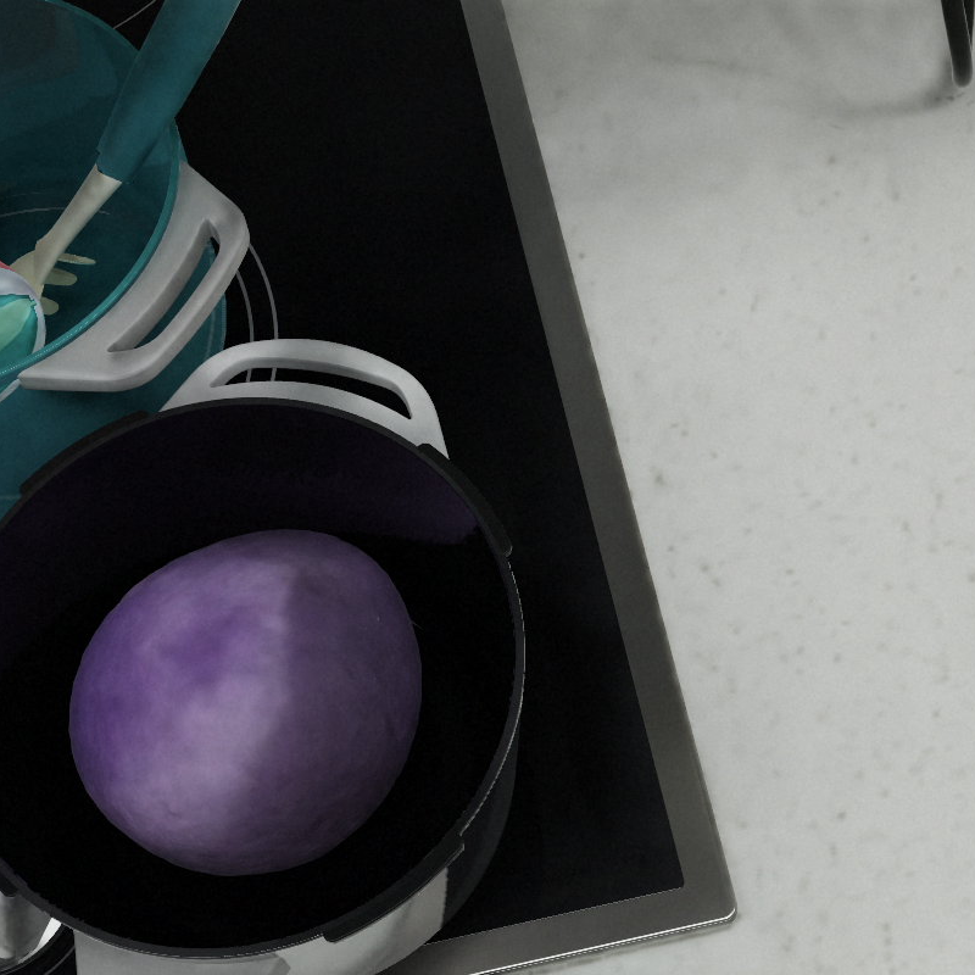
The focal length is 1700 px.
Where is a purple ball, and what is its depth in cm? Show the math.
Location: (251, 679)
Edge pixels: (75, 764), (419, 650)
Apparent span = sqrt((419 - 75)^2 + (764 - 650)^2) = 362 px
Real span: about 7.5 cm
Depth = focal length * real span / apparent span = 1700 * 7.5 / 362 = 35.2 cm
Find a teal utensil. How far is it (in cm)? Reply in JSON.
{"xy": [167, 87], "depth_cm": 36.8}
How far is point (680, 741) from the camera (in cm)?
40.2
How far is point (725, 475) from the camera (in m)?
0.438
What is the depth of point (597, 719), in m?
0.405
